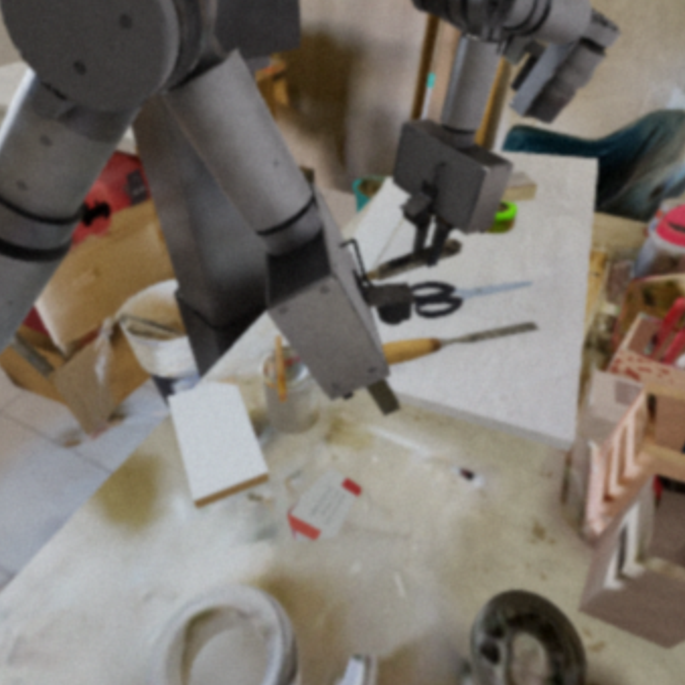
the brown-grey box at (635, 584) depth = 38.4 cm
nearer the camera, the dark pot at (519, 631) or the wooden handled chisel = The dark pot
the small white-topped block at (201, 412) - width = 8.7 cm
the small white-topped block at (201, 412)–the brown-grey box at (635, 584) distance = 47.3 cm
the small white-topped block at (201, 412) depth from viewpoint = 59.0 cm
